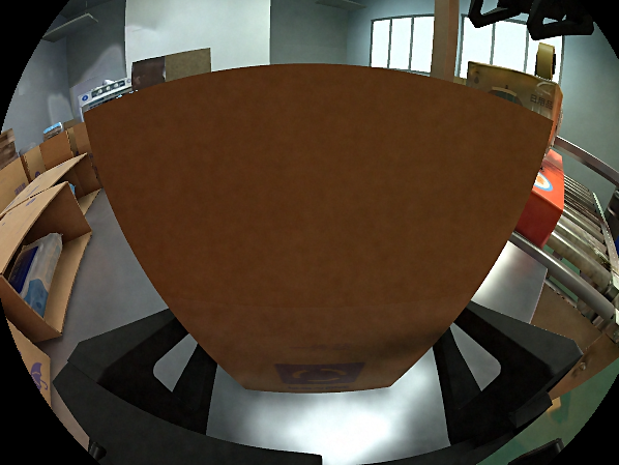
Relative to my gripper, is the spot at pixel (x=553, y=325) on the left or the right?
right
Per the end effector's camera, does it need to go up or down to point at the spot at pixel (x=497, y=69)?
up
how far till the fingertips are even with the spot at pixel (x=541, y=207)
4.3in
My hand camera: how far up or down to the spot at pixel (x=553, y=325) from my aim?
5.9in down
If I wanted my jaws lined up with the spot at pixel (x=541, y=207), how far would I slide sideways?
11.0in right
What lateral offset separates the spot at pixel (x=497, y=69) from the gripper's fingertips?
11.7in right
Distance from the jaw tips to the spot at pixel (x=553, y=325) along the approach axis?
1.0in
